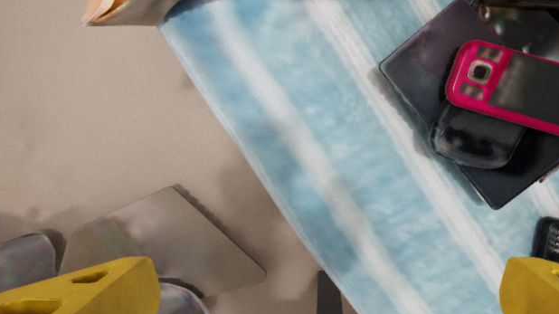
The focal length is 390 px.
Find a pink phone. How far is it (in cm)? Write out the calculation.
Location: (529, 90)
Edges: (516, 122), (535, 55)
Size in the image = √((535 - 516)² + (122 - 55)²) = 70 px
Physical size ≈ 5.0 cm
Depth = focal length × physical size / size in the image = 390 × 5.0 / 70 = 27.9 cm
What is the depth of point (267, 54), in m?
0.348
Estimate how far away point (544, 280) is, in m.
0.075
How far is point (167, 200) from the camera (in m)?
0.740
